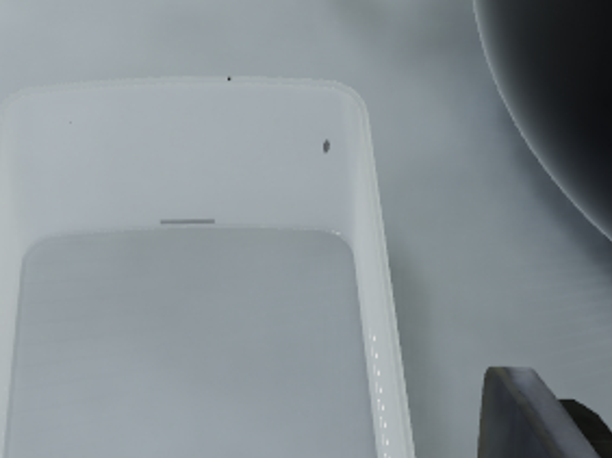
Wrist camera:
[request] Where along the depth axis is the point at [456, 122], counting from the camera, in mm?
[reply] Roughly 307 millimeters from the viewpoint.
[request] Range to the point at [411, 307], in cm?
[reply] Roughly 27 centimeters.
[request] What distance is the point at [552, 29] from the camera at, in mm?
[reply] 241 millimeters, roughly.
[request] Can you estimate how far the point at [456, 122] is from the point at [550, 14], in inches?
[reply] About 3 inches apart.
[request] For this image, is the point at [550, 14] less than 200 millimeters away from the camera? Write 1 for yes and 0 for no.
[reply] 0
